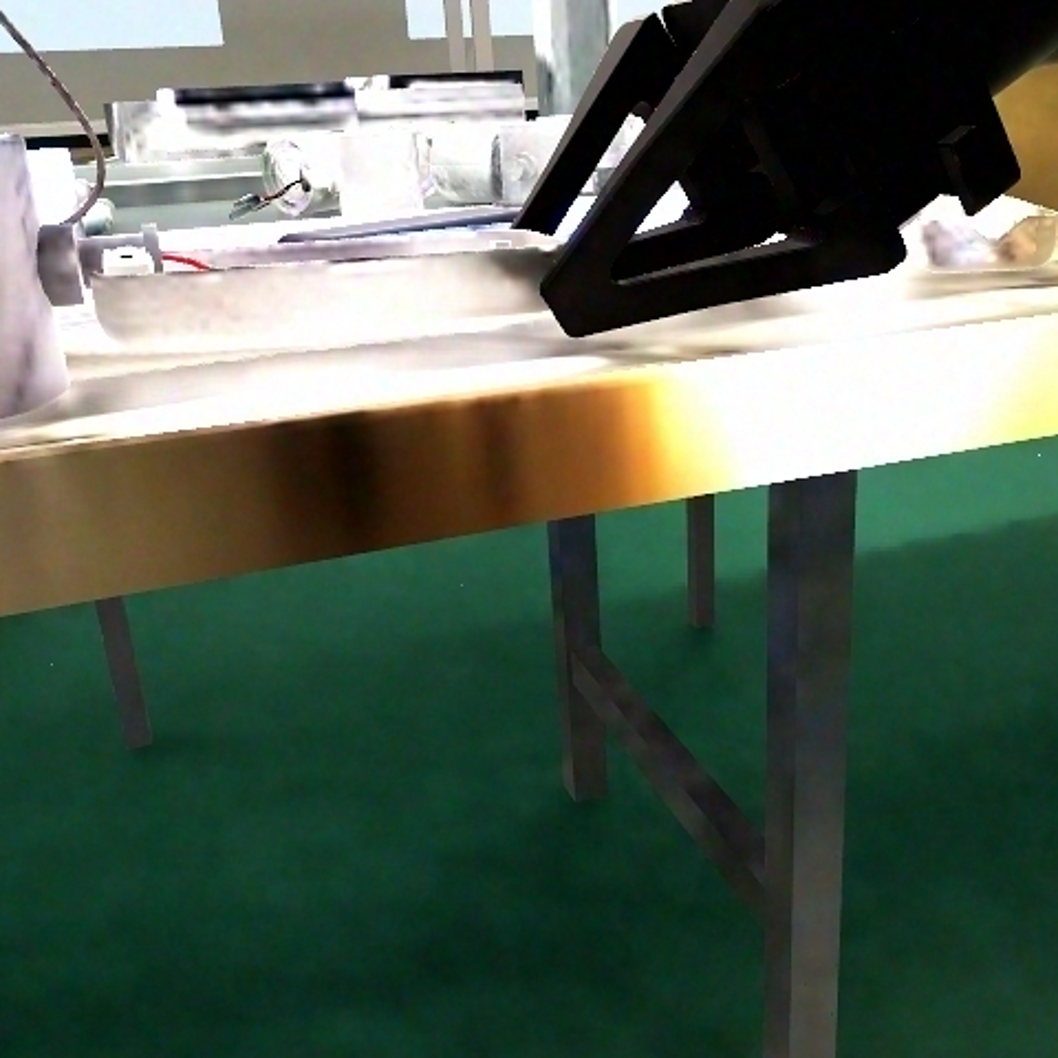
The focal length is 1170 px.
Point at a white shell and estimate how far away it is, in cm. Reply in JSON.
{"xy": [452, 292], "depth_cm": 25.6}
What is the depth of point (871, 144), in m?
0.254
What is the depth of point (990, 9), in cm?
27.1
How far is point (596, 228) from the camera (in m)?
0.256
